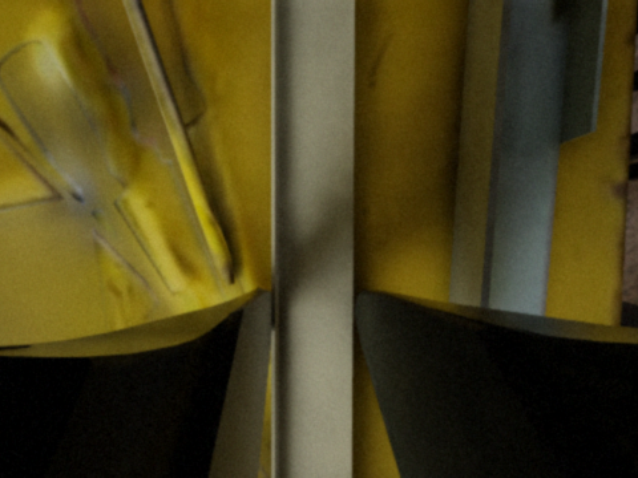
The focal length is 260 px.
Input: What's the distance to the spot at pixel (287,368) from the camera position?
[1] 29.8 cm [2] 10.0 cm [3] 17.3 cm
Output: 2
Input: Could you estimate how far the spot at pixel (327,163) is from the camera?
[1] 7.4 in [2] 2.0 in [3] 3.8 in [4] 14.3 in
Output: 3
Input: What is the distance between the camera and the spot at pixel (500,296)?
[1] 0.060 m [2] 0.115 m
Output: 2
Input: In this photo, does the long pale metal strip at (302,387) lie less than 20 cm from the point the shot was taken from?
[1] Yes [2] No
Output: 1
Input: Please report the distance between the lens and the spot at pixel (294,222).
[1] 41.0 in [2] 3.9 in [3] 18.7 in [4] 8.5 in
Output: 2
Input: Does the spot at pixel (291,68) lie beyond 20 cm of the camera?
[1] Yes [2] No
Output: 2
